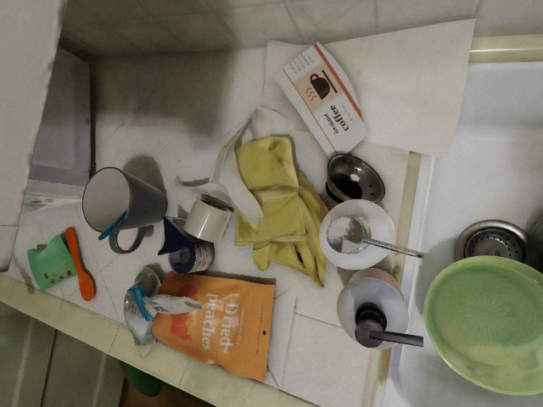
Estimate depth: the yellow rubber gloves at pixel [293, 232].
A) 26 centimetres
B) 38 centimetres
B)
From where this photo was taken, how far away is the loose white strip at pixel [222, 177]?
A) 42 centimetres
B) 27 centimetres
A)
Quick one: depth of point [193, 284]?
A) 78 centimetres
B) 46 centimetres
B)
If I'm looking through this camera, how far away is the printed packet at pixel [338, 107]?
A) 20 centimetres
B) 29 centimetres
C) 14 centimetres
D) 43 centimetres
D)
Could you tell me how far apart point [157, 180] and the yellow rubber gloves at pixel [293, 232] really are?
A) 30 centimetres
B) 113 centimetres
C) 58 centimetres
A)
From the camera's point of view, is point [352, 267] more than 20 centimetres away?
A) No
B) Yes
B)
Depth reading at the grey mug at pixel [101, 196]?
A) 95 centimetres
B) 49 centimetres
B)
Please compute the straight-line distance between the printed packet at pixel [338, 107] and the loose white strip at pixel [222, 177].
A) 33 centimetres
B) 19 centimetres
B)
